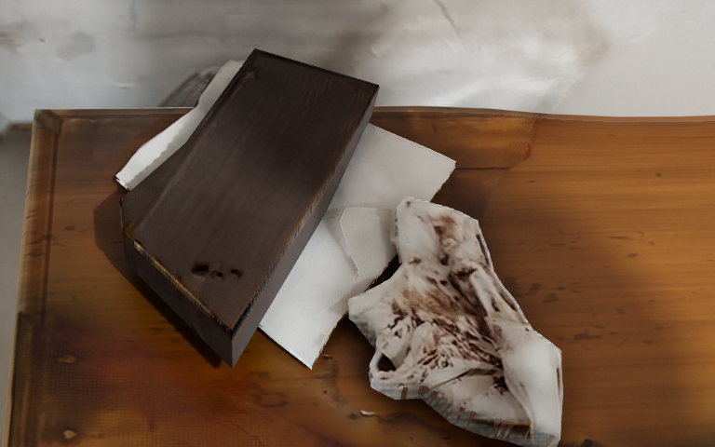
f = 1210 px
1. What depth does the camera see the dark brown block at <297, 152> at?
18.3 inches
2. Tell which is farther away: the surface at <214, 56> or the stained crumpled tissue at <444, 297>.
the surface at <214, 56>
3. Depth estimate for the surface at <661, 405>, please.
17.2 inches
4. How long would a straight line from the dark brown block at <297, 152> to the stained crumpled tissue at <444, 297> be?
3.2 inches
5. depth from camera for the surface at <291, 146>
18.4 inches
